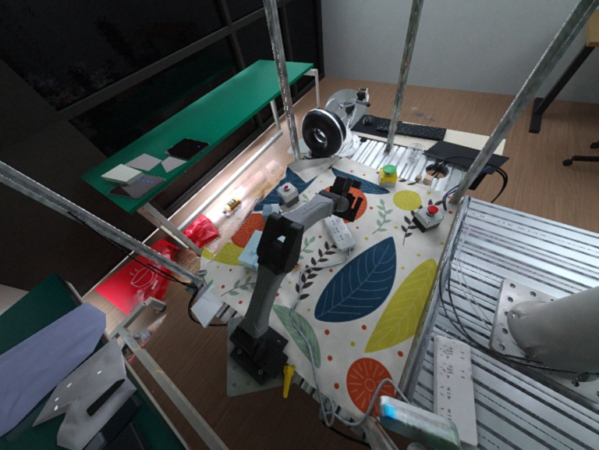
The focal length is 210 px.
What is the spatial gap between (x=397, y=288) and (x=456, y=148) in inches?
32.26

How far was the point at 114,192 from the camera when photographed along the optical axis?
1282 millimetres

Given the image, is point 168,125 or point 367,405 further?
point 168,125

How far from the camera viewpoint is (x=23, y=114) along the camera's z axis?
1.214 m

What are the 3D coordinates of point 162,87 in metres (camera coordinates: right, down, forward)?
(-1.148, -1.155, 1.767)

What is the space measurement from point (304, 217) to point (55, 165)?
1.881 meters

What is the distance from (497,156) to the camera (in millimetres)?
995

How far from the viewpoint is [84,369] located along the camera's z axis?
2.366 feet

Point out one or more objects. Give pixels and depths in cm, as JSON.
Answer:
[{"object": "black flat panel", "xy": [449, 149], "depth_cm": 106.8}, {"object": "lilac bag", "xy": [33, 378], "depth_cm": 70.7}, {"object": "grey power cable", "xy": [331, 404], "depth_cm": 58.1}, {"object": "white power strip", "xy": [338, 224], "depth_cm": 90.0}, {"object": "black keyboard", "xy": [424, 131], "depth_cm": 117.7}]

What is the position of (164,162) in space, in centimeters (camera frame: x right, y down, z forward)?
(-89.1, -41.6, 139.5)

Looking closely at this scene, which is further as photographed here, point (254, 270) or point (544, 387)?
point (254, 270)

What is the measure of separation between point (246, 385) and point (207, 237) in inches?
59.53

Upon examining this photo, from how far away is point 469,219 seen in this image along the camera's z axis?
2.544 feet

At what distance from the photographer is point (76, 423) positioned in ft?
2.081

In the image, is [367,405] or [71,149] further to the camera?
[71,149]

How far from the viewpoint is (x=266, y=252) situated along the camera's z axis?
50.6 centimetres

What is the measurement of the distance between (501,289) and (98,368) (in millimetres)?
1311

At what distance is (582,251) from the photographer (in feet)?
2.162
